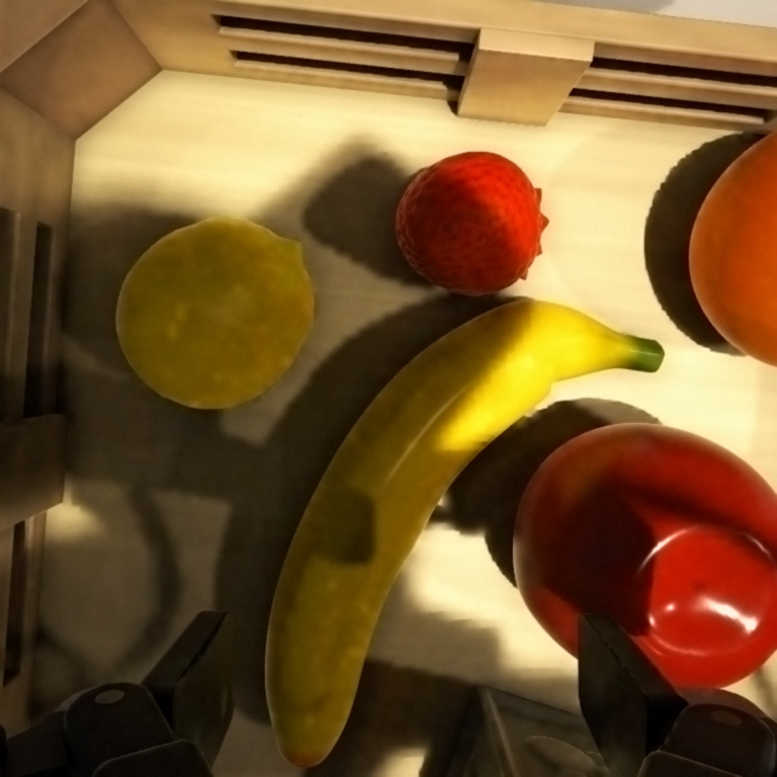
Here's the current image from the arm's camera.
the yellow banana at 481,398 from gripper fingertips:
74 millimeters.
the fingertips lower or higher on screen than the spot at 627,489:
Lower.
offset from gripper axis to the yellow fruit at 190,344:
Left 56 millimeters; up 68 millimeters.
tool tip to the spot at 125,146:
183 millimeters.
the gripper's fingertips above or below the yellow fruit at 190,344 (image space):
Below.
